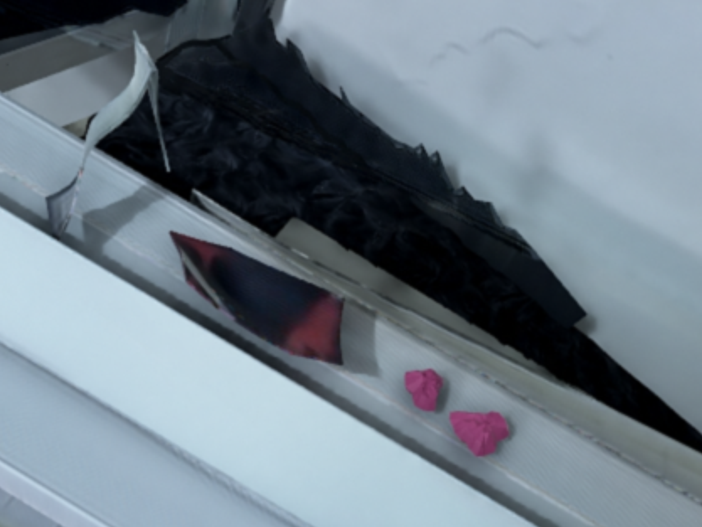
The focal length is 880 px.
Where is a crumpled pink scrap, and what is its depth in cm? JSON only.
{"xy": [483, 440], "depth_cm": 29.6}
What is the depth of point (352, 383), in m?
0.303
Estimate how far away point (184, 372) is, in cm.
27.0
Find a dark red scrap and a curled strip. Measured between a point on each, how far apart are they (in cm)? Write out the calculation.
Dark red scrap: at (297, 314), depth ≈ 29.3 cm
Curled strip: at (64, 204), depth ≈ 29.3 cm
Offset in the image plane ≈ 8.5 cm
Depth offset = 29.3 − 29.3 = 0.0 cm
Distance = √(offset in the image plane² + depth offset²) = √(8.5² + 0.0²) = 8.5 cm
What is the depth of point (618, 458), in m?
0.320
